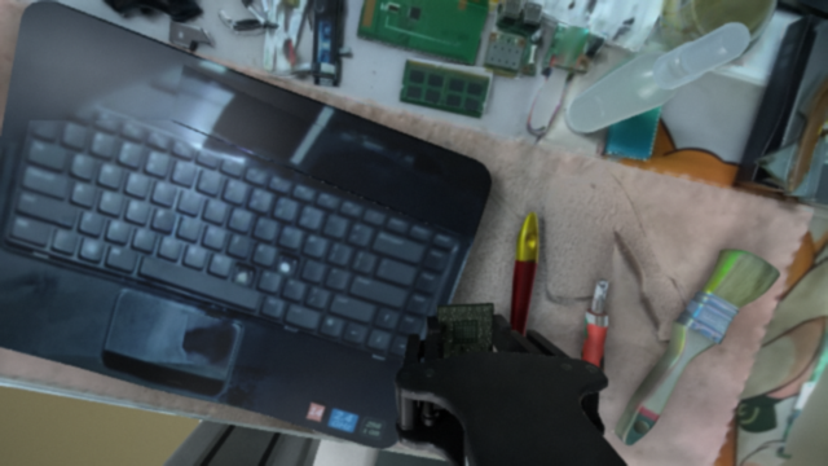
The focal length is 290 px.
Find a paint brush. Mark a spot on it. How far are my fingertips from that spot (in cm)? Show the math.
Where the fingertips would meet: at (464, 329), depth ≈ 19.2 cm
Paint brush: at (719, 302), depth ≈ 24.7 cm
Ahead = object depth - fingertip depth = 24.7 - 19.2 = 5.5 cm
Right of the fingertips ≈ 22.9 cm
Down from the fingertips ≈ -0.5 cm
Distance = √(ahead² + right² + down²) = √(5.5² + 22.9² + (-0.5)²) = 23.6 cm
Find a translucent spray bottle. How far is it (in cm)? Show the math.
Position in the image: (594, 110)
Edges: (569, 113), (683, 67)
Size in pixels = √((683 - 569)² + (113 - 67)²) = 123 px
True size ≈ 8.1 cm
Distance = focal length · true size / size in pixels = 290 · 8.1 / 123 = 19.1 cm
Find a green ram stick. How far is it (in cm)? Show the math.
Position in the image: (472, 82)
Edges: (403, 75), (489, 90)
Size in pixels = √((489 - 403)² + (90 - 75)²) = 87 px
True size ≈ 6.9 cm
Distance = focal length · true size / size in pixels = 290 · 6.9 / 87 = 23.0 cm
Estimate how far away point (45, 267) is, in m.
0.210
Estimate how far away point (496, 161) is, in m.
0.238
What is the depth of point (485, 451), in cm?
8.5
